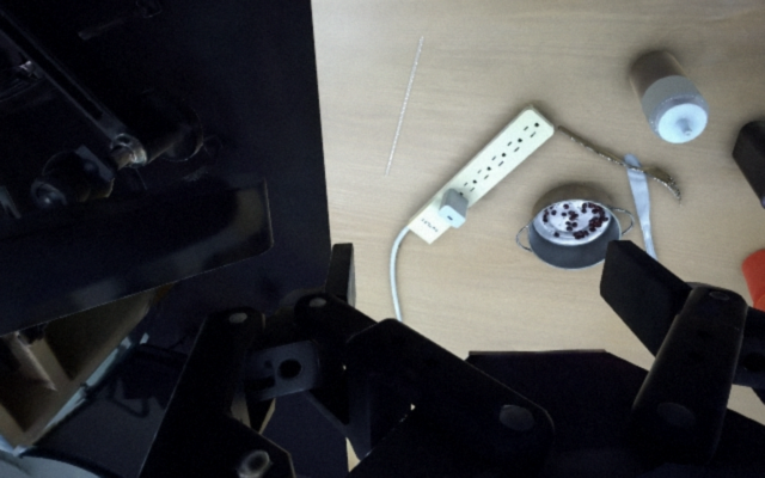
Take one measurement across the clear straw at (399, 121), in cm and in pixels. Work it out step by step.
Actual size ~ 20.9 cm
Edge pixels: (386, 176), (422, 35)
Apparent size = sqrt((422 - 386)**2 + (176 - 35)**2) = 146 px
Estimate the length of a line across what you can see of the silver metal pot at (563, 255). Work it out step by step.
Actual size ~ 12.5 cm
Edge pixels: (551, 266), (599, 191)
Apparent size = sqrt((599 - 551)**2 + (266 - 191)**2) = 89 px
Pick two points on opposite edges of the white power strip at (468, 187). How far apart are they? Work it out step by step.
Actual size ~ 25.2 cm
Edge pixels: (419, 235), (543, 116)
Apparent size = sqrt((543 - 419)**2 + (235 - 116)**2) = 172 px
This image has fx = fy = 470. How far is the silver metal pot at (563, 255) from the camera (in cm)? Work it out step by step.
Distance = focal length * actual size / apparent size = 470 * 12.5 / 89 = 66.0 cm
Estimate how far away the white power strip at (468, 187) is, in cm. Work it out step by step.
Distance = focal length * actual size / apparent size = 470 * 25.2 / 172 = 68.9 cm
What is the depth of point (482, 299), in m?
0.83
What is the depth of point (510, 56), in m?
0.58
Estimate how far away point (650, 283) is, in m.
0.13
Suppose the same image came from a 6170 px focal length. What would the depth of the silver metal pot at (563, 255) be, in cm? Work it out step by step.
Distance = focal length * actual size / apparent size = 6170 * 12.5 / 89 = 866.6 cm
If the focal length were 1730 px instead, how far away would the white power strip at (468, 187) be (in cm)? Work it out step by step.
Distance = focal length * actual size / apparent size = 1730 * 25.2 / 172 = 253.5 cm
